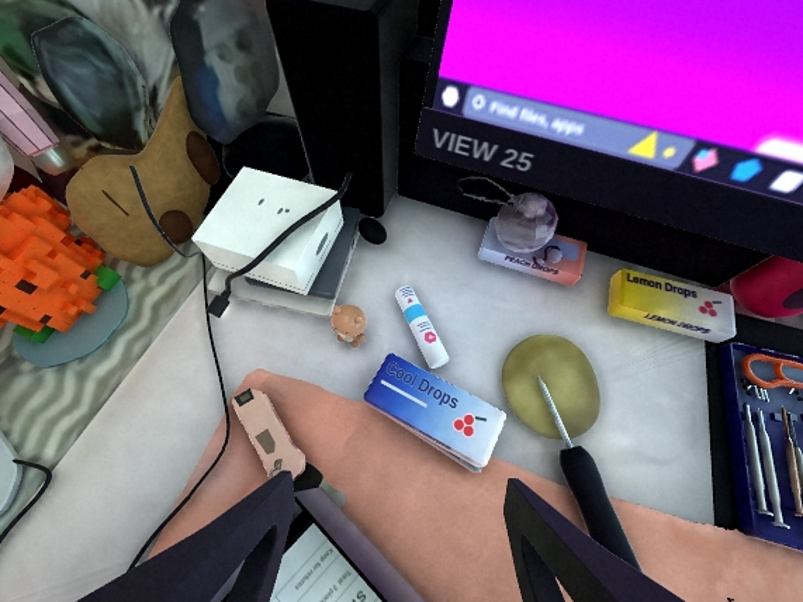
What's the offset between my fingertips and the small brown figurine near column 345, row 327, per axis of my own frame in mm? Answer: left 40; up 7; forward 137
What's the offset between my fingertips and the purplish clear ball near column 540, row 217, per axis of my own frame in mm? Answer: right 101; up 80; forward 182
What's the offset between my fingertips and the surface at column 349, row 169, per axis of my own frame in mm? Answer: left 45; up 116; forward 214
